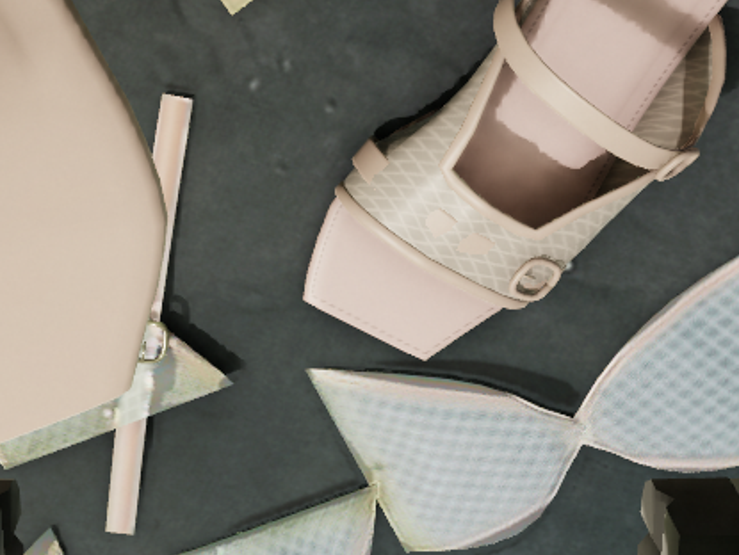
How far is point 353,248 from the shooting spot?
602 millimetres

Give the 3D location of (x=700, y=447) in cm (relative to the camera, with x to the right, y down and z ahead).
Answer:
(14.4, 7.4, 64.3)

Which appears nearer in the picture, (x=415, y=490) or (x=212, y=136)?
(x=212, y=136)

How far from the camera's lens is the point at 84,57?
22.7 centimetres

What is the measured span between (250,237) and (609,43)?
0.542ft

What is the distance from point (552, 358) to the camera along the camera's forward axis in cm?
62.9

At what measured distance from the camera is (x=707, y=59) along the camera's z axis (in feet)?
1.878

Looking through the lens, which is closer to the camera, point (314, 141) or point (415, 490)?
point (314, 141)

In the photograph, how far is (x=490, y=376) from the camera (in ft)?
2.069

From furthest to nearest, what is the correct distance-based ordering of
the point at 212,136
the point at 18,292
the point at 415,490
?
the point at 415,490, the point at 212,136, the point at 18,292

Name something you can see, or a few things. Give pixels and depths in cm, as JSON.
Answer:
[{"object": "pink sandal", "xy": [449, 232], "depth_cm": 56.9}]

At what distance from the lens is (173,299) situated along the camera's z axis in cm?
61.4

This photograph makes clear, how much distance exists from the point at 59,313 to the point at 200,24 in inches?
12.43

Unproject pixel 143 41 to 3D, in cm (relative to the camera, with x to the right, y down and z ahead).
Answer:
(-9.0, -9.4, 57.8)

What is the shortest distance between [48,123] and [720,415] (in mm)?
459

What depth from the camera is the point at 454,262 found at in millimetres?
575

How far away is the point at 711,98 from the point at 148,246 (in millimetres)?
342

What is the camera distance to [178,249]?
0.607 meters
